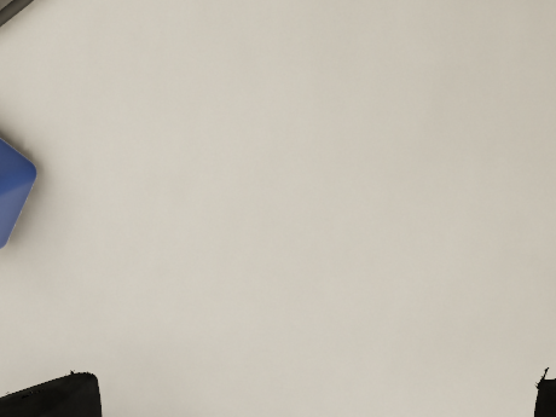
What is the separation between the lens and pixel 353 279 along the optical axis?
37.8 centimetres

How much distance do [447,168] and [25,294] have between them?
0.19 metres

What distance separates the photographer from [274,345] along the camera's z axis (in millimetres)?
400

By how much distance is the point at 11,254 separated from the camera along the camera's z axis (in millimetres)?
440

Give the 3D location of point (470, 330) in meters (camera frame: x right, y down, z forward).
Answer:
(0.068, 0.043, 0.366)

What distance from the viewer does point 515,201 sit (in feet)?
1.14

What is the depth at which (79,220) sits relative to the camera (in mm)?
420

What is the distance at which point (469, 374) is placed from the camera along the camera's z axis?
1.216 ft

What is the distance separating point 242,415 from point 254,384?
16mm

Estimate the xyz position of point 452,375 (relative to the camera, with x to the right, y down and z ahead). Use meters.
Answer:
(0.063, 0.060, 0.373)

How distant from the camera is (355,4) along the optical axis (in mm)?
348

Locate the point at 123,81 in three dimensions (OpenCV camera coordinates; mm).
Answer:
(-58, -47, 393)

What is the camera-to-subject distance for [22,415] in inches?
5.29

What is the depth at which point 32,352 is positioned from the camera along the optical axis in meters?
0.45
